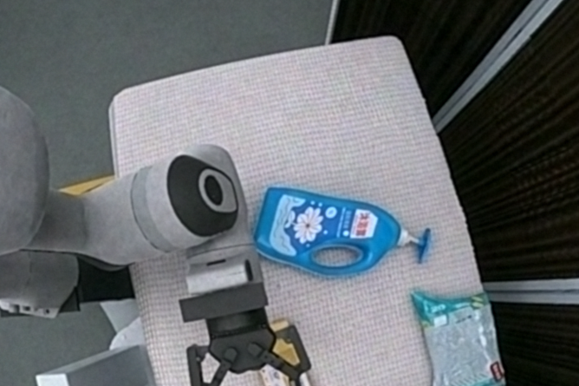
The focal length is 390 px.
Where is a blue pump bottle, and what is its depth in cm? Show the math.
Location: (311, 219)
Endpoints: (334, 276), (349, 199)
Size in pixels = √((349 - 334)² + (276 - 199)²) = 78 px
Actual size ≈ 13.1 cm
Distance from the camera = focal length × actual size / size in pixels = 390 × 13.1 / 78 = 65.5 cm
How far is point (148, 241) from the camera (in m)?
0.367
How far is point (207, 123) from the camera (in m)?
0.739
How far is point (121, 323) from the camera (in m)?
1.146
